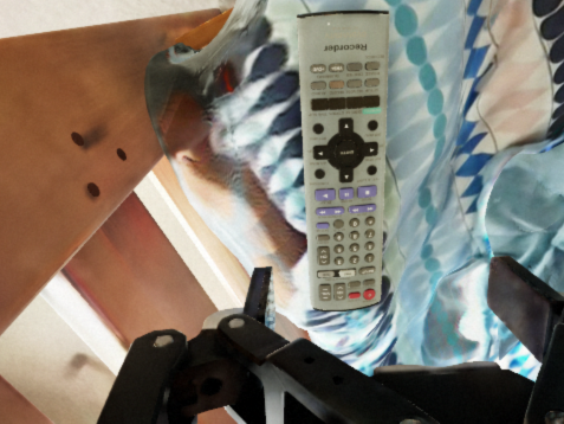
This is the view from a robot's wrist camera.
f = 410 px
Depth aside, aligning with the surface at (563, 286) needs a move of 247 millimeters to the right and 125 millimeters down.
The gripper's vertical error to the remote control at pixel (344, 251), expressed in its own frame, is 31 millimeters down.
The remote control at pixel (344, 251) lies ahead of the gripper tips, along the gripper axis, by 97 millimeters.
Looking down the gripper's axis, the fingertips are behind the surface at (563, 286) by 227 millimeters.
